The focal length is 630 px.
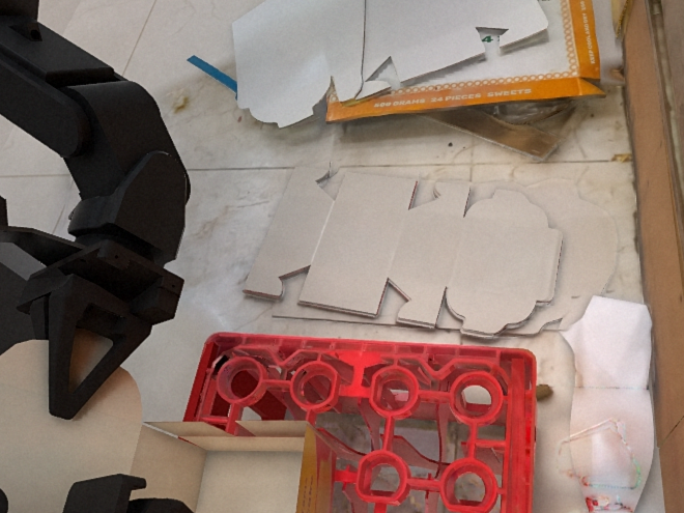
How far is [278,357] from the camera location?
1.824 ft

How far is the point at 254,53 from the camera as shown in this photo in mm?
1052

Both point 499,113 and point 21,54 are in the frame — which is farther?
point 499,113

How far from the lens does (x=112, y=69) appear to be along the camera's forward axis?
519 mm

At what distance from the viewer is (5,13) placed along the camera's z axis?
0.54m

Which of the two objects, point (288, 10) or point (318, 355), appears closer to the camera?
point (318, 355)

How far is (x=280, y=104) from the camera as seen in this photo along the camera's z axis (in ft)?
3.12

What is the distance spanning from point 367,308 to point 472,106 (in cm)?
32.3

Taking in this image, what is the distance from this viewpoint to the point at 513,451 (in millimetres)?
462

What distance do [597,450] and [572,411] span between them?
1.85 inches

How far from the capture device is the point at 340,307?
0.79m

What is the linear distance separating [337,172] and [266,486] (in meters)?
0.52

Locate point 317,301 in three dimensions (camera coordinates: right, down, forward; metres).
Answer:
(-0.030, 0.057, 0.800)

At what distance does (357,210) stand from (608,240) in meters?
0.33

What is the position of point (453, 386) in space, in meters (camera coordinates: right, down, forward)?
(0.089, 0.103, 0.492)

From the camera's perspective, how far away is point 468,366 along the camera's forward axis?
506 mm

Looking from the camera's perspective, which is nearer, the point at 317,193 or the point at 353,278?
the point at 353,278

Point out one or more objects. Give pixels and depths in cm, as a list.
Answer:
- red crate [237, 359]: 55.1 cm
- white folded paper [610, 464]: 61.7 cm
